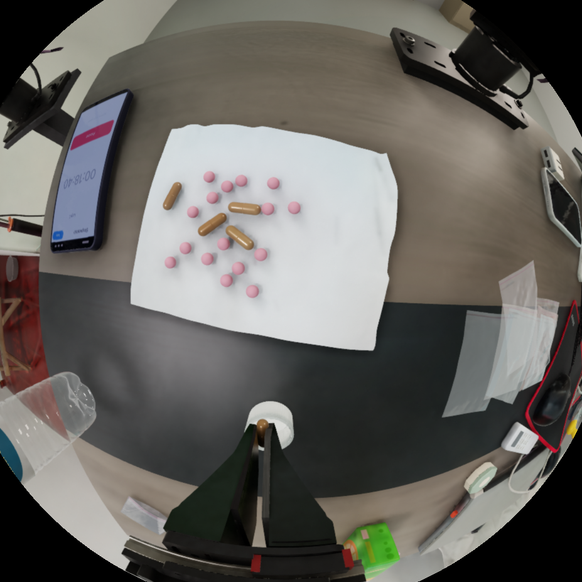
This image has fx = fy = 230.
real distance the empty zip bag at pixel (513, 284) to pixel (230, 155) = 11 inches.
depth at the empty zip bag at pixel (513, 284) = 6 inches.
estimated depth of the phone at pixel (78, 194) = 5 inches.
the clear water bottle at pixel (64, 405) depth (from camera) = 4 inches.
